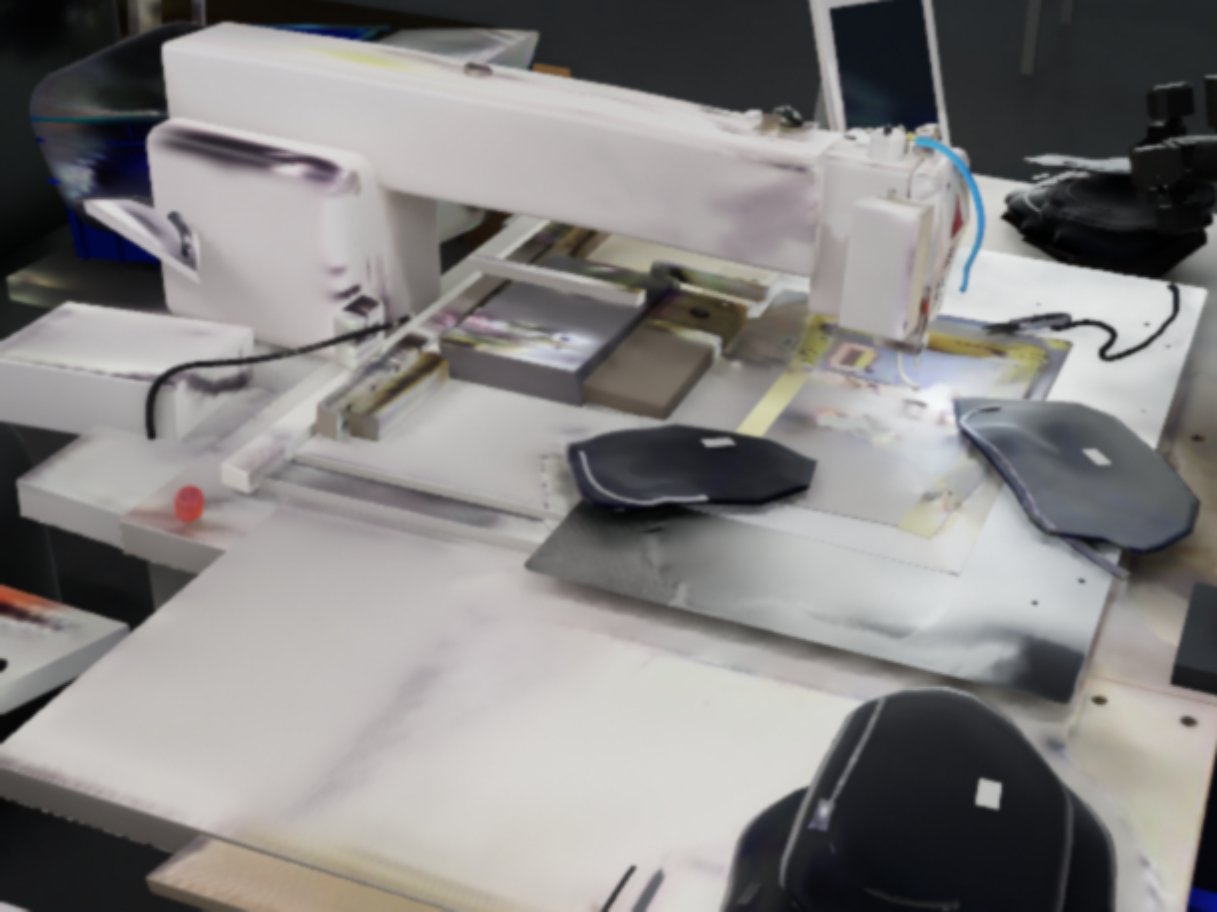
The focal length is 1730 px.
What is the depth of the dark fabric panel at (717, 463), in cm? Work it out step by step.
Physical size ≈ 25.6 cm
Opposite edges: (569, 471), (817, 459)
Size in pixels = √((817 - 569)² + (471 - 459)²) = 248 px
Depth = focal length × physical size / size in pixels = 1730 × 25.6 / 248 = 178.6 cm
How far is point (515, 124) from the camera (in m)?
1.85
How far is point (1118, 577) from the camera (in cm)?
163.2
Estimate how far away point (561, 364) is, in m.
1.88
